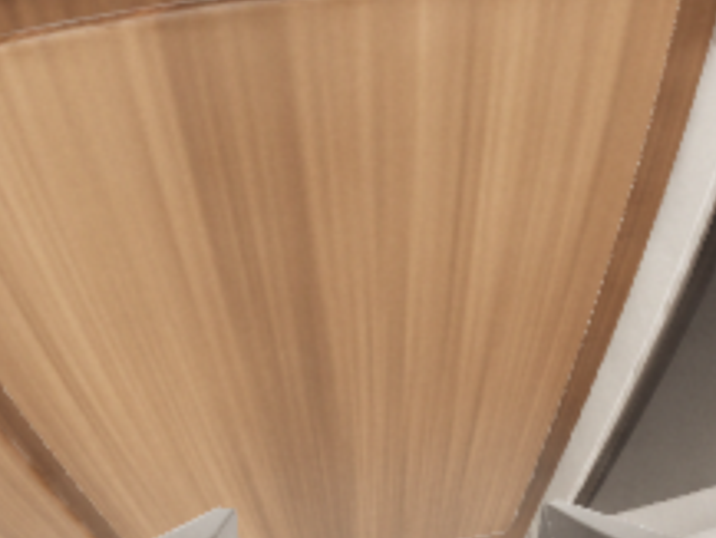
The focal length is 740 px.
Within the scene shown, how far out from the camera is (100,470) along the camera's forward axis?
0.582 meters

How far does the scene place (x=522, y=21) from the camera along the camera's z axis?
32.6 centimetres

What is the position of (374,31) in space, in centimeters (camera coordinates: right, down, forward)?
(0.8, -10.6, 31.9)

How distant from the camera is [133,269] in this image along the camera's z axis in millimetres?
408

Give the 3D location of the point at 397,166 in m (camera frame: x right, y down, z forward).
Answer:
(0.021, -0.053, 0.382)

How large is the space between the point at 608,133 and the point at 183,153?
0.749ft

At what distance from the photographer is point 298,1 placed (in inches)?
11.88

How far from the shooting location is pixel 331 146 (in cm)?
36.5

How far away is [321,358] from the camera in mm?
501

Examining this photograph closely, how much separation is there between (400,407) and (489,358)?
0.083 m

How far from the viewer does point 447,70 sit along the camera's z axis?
341mm

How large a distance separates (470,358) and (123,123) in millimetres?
307

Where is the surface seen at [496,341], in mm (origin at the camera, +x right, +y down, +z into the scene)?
(99, 52, 521)

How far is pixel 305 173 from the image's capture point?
376mm

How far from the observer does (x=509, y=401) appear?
59.1 cm

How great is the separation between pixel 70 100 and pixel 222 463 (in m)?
0.370
